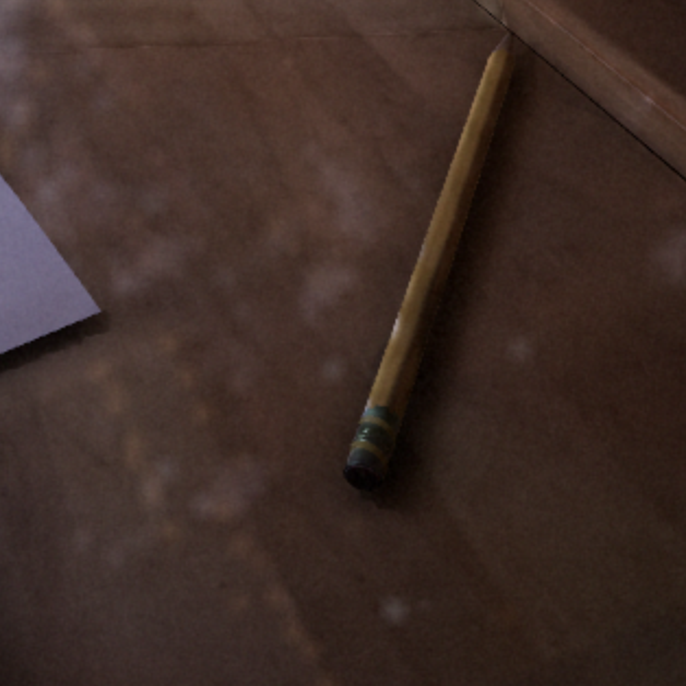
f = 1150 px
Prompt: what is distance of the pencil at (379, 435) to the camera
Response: about 212 millimeters

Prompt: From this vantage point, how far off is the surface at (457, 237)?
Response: about 258 millimeters

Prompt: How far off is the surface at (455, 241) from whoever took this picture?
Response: about 257 millimeters

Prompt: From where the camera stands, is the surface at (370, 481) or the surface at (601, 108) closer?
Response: the surface at (370, 481)

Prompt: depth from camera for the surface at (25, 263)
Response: about 258 millimeters

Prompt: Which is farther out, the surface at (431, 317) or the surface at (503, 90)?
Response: the surface at (503, 90)

